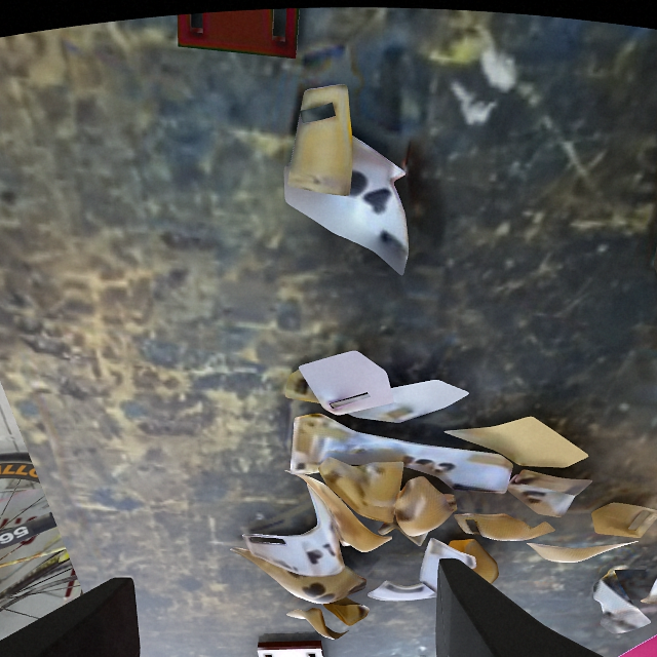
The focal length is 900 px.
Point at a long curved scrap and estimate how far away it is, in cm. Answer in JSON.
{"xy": [308, 449], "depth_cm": 30.7}
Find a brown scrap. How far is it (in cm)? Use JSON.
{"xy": [356, 530], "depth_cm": 31.7}
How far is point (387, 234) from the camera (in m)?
0.25
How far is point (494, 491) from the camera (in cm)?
32.5
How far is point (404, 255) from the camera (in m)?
0.25
